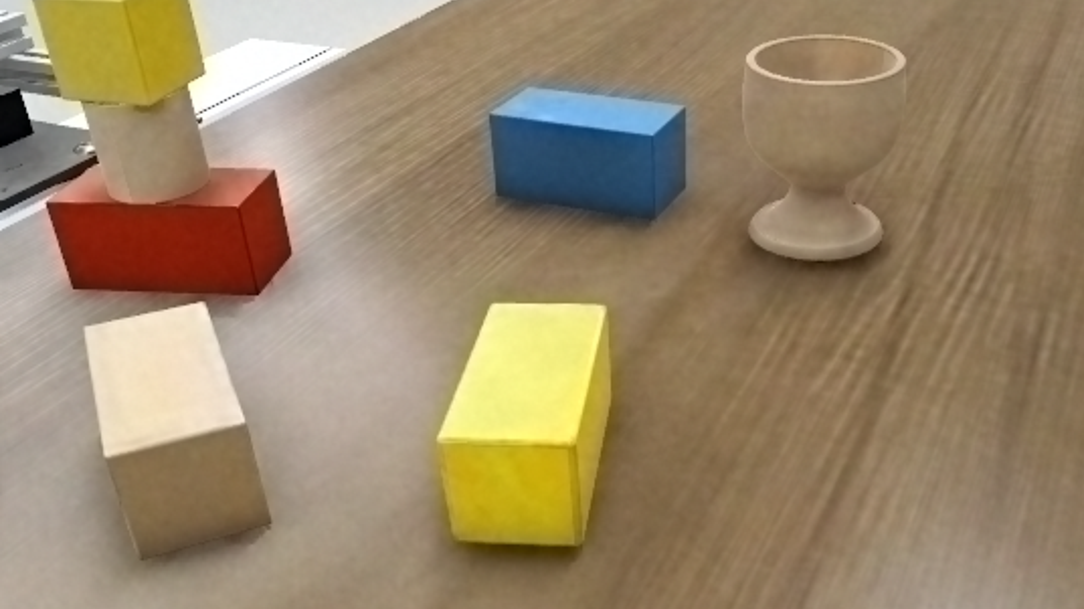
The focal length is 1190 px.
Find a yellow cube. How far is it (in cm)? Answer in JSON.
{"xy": [146, 21], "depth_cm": 32.6}
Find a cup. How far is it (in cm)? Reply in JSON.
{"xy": [828, 128], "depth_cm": 34.6}
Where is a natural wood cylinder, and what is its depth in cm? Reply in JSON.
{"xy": [162, 166], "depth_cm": 34.7}
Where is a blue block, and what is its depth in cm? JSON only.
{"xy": [638, 162], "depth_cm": 39.3}
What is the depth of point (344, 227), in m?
0.41
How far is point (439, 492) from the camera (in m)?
0.28
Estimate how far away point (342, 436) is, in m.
0.30
